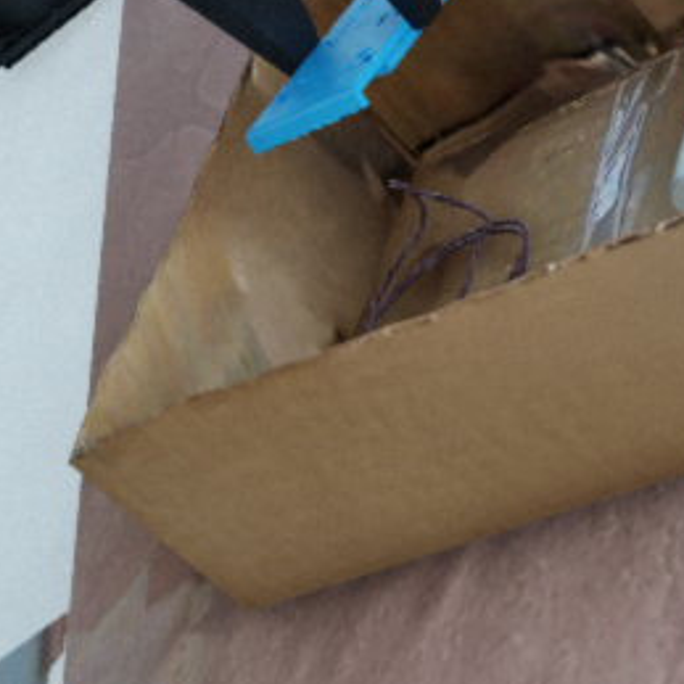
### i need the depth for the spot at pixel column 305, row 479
50.8 centimetres.

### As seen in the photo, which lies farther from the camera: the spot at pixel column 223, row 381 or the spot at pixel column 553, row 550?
The spot at pixel column 223, row 381.

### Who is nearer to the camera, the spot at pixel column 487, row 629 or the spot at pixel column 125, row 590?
The spot at pixel column 487, row 629.

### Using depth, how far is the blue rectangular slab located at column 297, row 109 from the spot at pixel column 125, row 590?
15.5 centimetres.

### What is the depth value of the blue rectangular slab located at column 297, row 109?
53.1 centimetres.

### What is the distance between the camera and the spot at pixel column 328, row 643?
52.6 centimetres.

